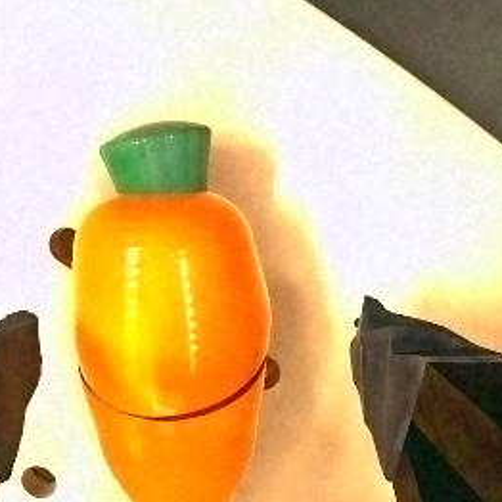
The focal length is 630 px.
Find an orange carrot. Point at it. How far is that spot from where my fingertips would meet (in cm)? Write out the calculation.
Where the fingertips would meet: at (197, 325), depth ≈ 10.8 cm
Orange carrot: at (179, 340), depth ≈ 9.9 cm
Ahead = object depth − fingertip depth = 9.9 − 10.8 = -0.9 cm
Right of the fingertips ≈ -0.3 cm
Down from the fingertips ≈ 0.1 cm
Straight-line distance = √(ahead² + right² + down²) = √((-0.9)² + (-0.3)² + 0.1²) = 1.0 cm
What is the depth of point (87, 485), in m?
0.135
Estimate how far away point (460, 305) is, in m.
0.135
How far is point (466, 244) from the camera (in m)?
0.134
